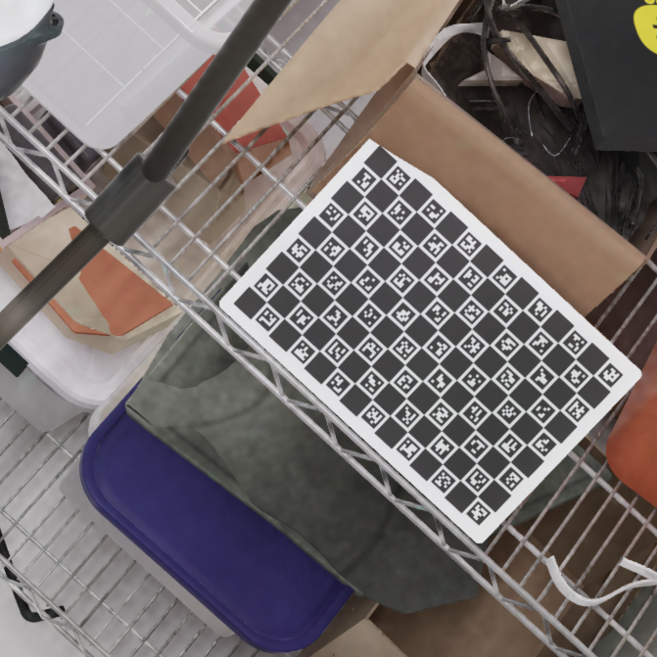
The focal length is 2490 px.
Ranking the point at <587, 619> and the point at <480, 211> by depth, the farther comes out as the point at <587, 619>.
Measured from the camera, the white bent strip @ <654, 581> is 212 centimeters away.
The point at <421, 192> lies at roughly 205 centimeters from the camera.
Comparing the point at <403, 621> with the point at <486, 89>, the nearer to the camera is the point at <486, 89>.
The depth of the point at <418, 307> is 206 centimeters.
The straight-line distance between the point at <403, 621> and the white bent strip @ <654, 581> is 64 centimeters.
